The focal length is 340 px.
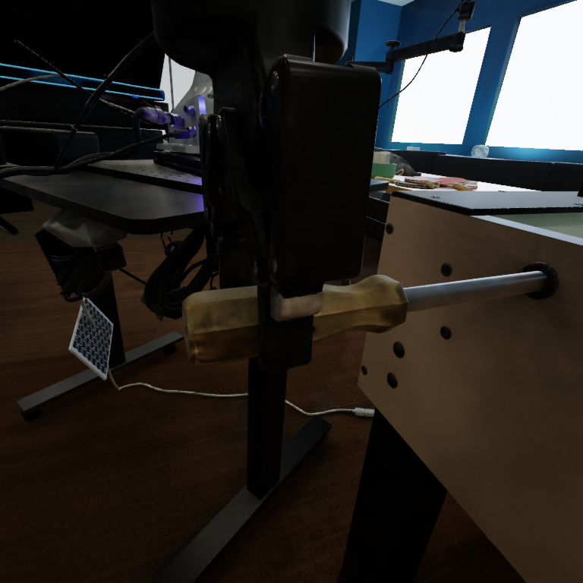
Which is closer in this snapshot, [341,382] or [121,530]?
[121,530]

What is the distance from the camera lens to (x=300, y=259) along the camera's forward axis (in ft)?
0.311

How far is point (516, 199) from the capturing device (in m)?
0.399

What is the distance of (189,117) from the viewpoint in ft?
1.865

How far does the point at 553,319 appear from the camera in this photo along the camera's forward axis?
0.256m

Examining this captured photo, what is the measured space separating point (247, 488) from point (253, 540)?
0.112m

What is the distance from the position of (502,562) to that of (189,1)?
1.168m

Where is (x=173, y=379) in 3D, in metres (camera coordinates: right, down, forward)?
(-0.472, 0.350, 1.350)

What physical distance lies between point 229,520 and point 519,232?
87.4cm

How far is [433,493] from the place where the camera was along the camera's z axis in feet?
1.728

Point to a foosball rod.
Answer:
[377,304]

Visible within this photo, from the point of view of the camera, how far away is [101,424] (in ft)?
3.677

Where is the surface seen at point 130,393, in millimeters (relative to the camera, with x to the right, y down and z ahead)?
(-602, 381, 1261)

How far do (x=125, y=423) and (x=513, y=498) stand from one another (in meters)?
1.149

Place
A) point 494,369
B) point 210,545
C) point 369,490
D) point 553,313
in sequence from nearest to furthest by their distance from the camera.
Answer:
point 553,313
point 494,369
point 369,490
point 210,545

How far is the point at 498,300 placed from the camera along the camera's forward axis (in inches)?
11.67

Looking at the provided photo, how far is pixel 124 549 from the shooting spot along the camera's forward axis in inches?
31.26

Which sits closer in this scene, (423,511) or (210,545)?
(423,511)
